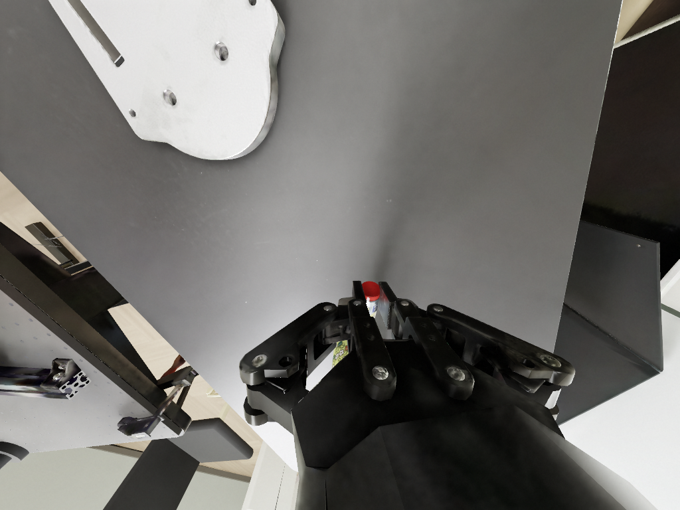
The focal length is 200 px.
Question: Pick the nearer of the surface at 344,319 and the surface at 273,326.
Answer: The surface at 344,319.

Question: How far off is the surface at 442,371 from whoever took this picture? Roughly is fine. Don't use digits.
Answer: Seven centimetres.

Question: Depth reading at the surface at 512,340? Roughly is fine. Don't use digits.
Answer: Nine centimetres.

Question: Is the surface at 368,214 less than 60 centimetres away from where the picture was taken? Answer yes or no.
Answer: Yes.

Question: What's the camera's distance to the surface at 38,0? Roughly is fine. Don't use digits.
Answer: Nineteen centimetres.

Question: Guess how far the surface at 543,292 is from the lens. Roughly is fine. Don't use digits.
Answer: Thirty centimetres.

